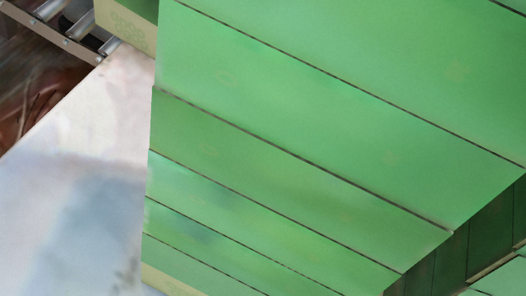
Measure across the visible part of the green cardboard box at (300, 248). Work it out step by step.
Real span ≈ 23.5 cm
Opposite edges: (147, 171), (384, 290)
Apparent span = √((384 − 147)² + (290 − 171)²) = 265 px
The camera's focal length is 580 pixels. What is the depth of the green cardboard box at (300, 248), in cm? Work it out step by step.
Depth = focal length × real span / apparent span = 580 × 23.5 / 265 = 51.4 cm
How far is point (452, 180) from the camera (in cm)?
36.6
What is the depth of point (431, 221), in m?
0.407
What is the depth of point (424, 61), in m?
0.303
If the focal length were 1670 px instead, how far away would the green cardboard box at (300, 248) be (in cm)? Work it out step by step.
Depth = focal length × real span / apparent span = 1670 × 23.5 / 265 = 148.1 cm
